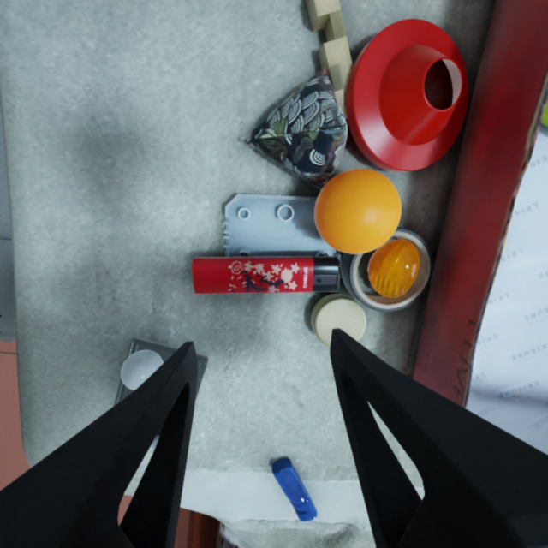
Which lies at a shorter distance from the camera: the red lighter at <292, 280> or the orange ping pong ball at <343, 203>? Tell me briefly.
The orange ping pong ball is closest.

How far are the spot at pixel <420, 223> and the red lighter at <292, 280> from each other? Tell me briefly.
Around 0.088 meters.

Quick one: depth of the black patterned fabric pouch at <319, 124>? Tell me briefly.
The depth is 0.122 meters.

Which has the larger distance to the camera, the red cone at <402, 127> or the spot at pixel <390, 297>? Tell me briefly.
It's the spot at pixel <390, 297>.

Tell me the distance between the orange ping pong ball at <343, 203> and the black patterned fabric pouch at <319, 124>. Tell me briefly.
It comes to 0.035 meters.

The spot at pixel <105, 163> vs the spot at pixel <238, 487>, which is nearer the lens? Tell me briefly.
The closer one is the spot at pixel <105, 163>.

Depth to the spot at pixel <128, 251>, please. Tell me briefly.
0.168 meters, roughly.

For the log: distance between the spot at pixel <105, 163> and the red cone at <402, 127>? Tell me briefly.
About 0.157 meters.

